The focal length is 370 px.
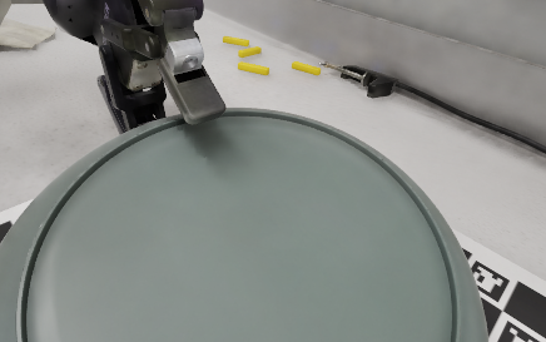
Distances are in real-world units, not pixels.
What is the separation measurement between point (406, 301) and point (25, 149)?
361mm

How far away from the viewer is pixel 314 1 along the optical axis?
0.66 meters

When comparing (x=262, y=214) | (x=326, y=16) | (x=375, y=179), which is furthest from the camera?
(x=326, y=16)

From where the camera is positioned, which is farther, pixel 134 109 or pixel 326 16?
pixel 326 16

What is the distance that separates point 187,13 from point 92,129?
27.5 cm

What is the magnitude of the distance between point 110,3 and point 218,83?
1.087 feet

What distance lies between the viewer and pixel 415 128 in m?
0.48

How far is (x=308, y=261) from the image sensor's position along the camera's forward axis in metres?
0.18

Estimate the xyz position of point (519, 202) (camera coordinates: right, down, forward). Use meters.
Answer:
(0.247, 0.031, 0.356)

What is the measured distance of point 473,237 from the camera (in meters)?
0.31

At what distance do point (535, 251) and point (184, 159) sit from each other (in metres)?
0.29

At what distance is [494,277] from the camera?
0.24m

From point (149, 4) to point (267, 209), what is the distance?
0.374 feet

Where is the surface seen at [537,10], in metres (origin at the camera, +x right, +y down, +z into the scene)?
(0.320, -0.192, 0.406)

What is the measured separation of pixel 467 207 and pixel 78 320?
12.69 inches

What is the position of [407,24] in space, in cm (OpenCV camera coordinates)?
(21.2, -22.9, 54.5)

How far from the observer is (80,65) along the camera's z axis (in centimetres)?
55.7

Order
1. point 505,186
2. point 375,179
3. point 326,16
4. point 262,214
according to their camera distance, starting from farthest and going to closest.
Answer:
point 326,16 → point 505,186 → point 375,179 → point 262,214

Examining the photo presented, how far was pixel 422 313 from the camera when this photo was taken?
169 millimetres

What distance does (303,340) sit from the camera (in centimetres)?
15.7

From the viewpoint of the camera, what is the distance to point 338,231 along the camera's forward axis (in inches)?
7.63

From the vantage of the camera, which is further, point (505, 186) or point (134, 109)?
point (505, 186)
